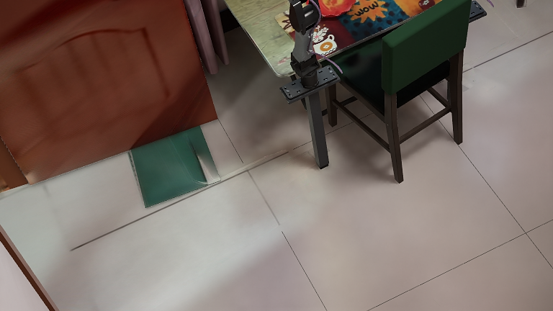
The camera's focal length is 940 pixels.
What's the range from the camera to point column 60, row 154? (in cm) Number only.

386

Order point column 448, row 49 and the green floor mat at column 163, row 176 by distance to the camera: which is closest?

point column 448, row 49

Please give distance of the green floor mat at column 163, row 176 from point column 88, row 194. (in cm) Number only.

32

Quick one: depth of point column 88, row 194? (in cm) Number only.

388

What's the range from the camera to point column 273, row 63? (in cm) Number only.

352

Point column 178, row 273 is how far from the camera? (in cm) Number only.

360

